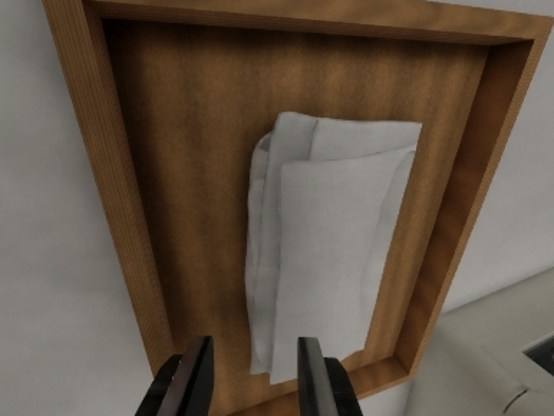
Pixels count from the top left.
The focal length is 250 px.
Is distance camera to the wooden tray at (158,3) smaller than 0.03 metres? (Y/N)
N

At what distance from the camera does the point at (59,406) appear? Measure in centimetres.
13.2 centimetres

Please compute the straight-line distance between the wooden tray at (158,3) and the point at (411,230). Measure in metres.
0.163 metres

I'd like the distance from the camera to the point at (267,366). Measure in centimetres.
15.4 centimetres

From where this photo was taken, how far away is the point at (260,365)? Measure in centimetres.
15.1 centimetres

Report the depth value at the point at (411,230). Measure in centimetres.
16.0 centimetres

